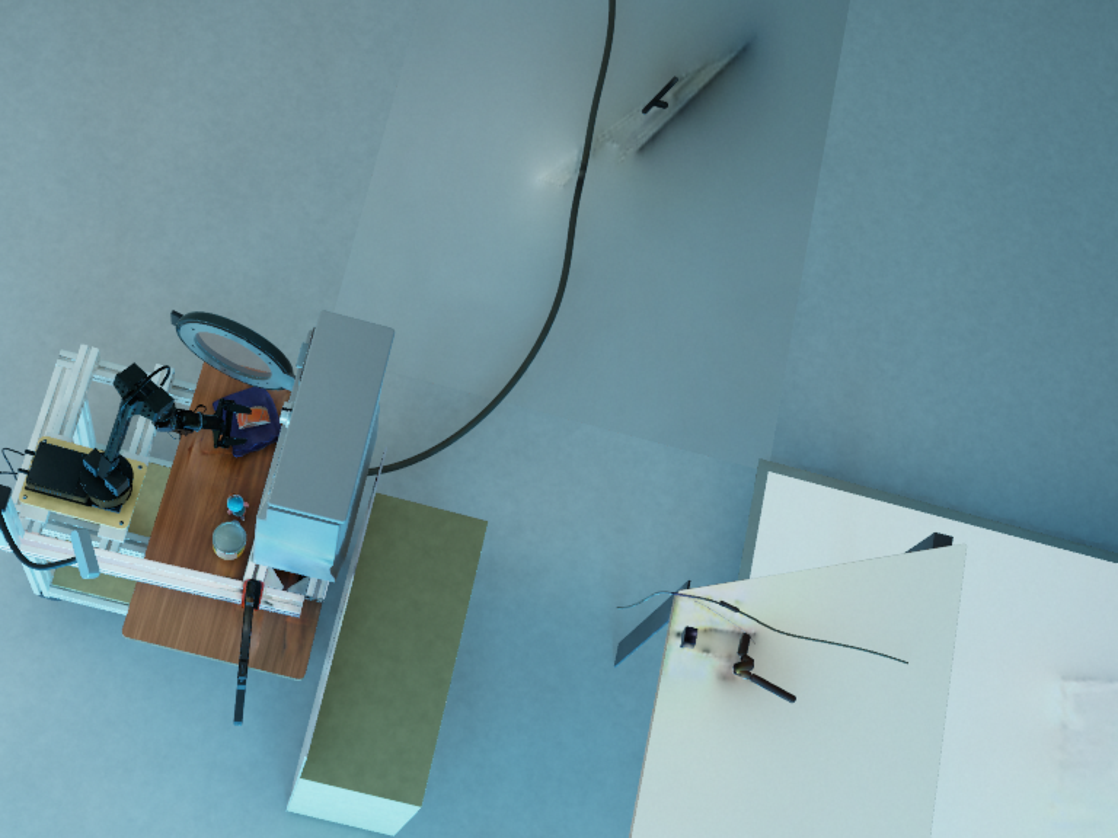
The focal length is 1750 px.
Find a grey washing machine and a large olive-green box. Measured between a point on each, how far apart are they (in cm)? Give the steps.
Grey washing machine: pixel (342, 421), depth ~ 314.8 cm
Large olive-green box: pixel (395, 626), depth ~ 369.1 cm
Gap in the image plane ~ 43.5 cm
Depth gap = 369.1 - 314.8 = 54.3 cm
Total distance = sqrt(gap in the image plane**2 + depth gap**2) = sqrt(43.5**2 + 54.3**2) = 69.6 cm
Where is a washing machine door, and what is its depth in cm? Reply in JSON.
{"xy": [249, 361], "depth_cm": 343.5}
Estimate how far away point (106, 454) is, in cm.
329.7
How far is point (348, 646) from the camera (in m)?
3.659
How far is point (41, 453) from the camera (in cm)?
341.3
